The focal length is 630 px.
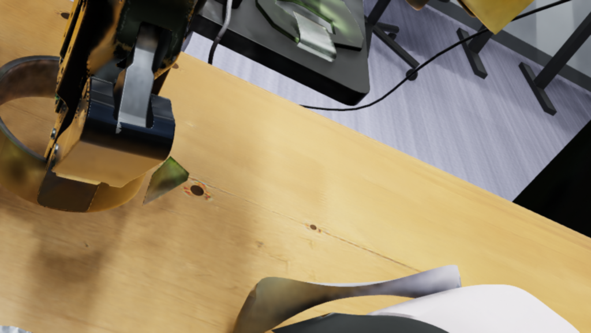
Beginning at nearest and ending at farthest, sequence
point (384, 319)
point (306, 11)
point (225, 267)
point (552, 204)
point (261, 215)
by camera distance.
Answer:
point (384, 319) < point (225, 267) < point (261, 215) < point (306, 11) < point (552, 204)

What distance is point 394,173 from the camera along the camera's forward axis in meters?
0.50

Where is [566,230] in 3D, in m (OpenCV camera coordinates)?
(0.248, 0.058, 0.576)

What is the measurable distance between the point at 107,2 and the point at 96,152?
0.05 meters

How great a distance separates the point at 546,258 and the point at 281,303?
12.25 inches

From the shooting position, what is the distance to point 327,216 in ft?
1.36

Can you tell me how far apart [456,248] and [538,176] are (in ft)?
1.72

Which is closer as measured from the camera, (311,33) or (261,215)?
(261,215)

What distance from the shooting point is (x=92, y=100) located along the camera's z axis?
0.604 ft

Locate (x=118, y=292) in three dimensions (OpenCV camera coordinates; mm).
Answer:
(-82, 58, 293)

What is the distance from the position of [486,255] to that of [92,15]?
362mm

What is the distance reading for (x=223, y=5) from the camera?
62.3cm

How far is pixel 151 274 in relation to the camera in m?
0.31

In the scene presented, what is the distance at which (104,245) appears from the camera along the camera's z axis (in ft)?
1.02

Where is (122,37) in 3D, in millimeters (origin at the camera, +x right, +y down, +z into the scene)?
(-51, -38, 186)

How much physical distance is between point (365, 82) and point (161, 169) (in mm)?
374

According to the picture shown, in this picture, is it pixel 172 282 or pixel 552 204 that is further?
pixel 552 204

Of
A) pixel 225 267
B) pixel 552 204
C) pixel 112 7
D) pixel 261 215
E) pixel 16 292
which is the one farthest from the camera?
pixel 552 204

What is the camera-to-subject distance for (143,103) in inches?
7.60

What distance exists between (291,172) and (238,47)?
0.21 m

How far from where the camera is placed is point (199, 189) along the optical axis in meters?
0.38

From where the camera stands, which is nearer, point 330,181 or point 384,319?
point 384,319

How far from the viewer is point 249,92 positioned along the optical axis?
1.599 feet
